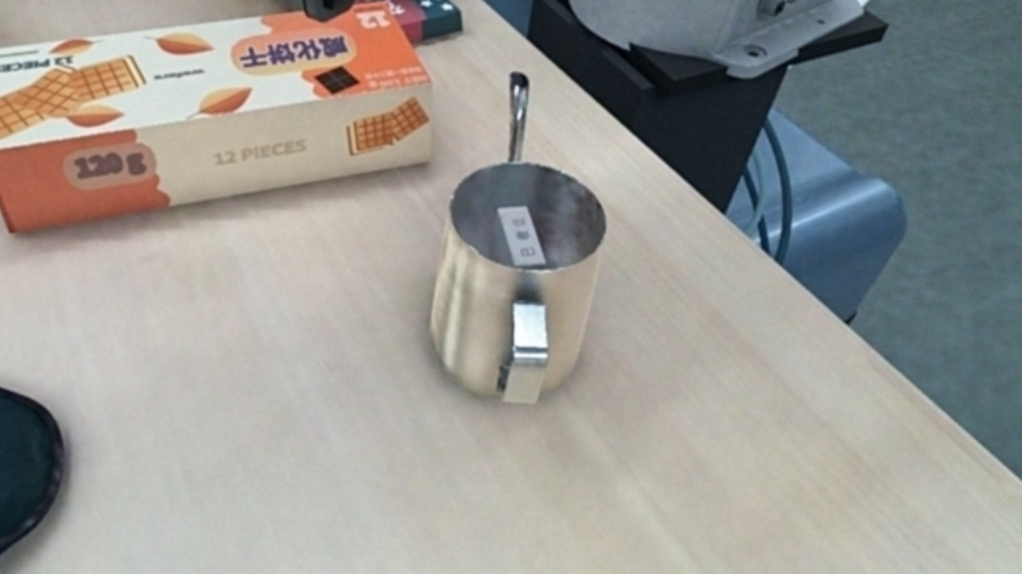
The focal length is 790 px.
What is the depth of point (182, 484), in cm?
30.5
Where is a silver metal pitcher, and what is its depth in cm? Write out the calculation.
Pixel: (499, 350)
Endpoints: (446, 223), (602, 254)
Apparent span = √((602 − 446)² + (254 − 223)²) = 159 px
Physical span ≈ 6.1 cm
Depth = focal length × physical span / apparent span = 790 × 6.1 / 159 = 30.3 cm
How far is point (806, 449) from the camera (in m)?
0.334
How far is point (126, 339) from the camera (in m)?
0.352
